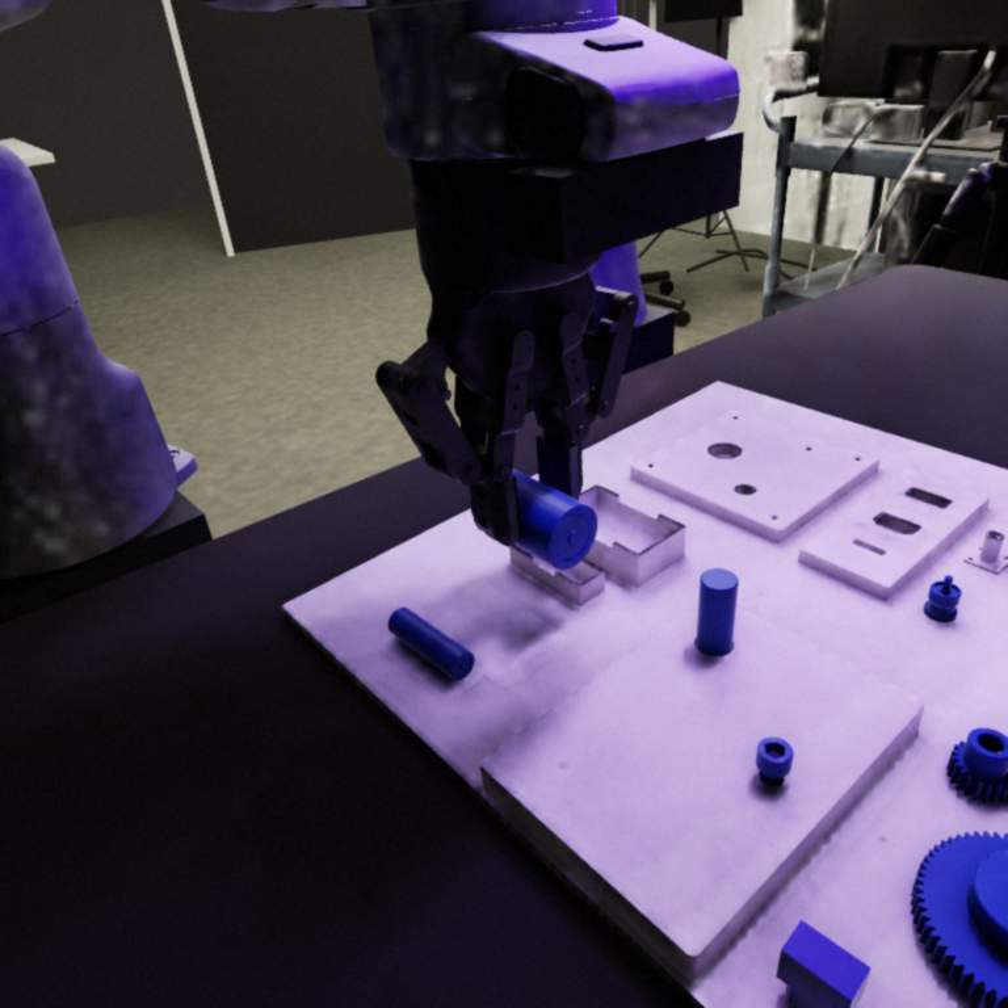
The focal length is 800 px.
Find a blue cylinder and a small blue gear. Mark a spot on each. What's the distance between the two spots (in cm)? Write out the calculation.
Blue cylinder: at (723, 587), depth ≈ 33.8 cm
Small blue gear: at (978, 776), depth ≈ 29.6 cm
Offset in the image plane ≈ 10.5 cm
Depth offset = 33.8 - 29.6 = 4.2 cm
Straight-line distance = sqrt(offset in the image plane^2 + depth offset^2) = sqrt(10.5^2 + 4.2^2) = 11.3 cm
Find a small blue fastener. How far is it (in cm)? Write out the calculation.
Location: (780, 760)
Edge pixels: (769, 786), (777, 737)
Size in pixels = sqrt((777 - 769)^2 + (786 - 737)^2) = 50 px
Actual size ≈ 1.8 cm
Distance from the camera = focal length * actual size / size in pixels = 800 * 1.8 / 50 = 28.8 cm
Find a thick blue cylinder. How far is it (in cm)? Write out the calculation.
Location: (546, 513)
Edge pixels: (529, 552), (560, 491)
Size in pixels = sqrt((560 - 529)^2 + (552 - 491)^2) = 68 px
Actual size ≈ 3.2 cm
Distance from the camera = focal length * actual size / size in pixels = 800 * 3.2 / 68 = 37.6 cm
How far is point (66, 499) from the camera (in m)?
0.48
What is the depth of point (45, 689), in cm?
40.1
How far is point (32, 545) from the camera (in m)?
0.48
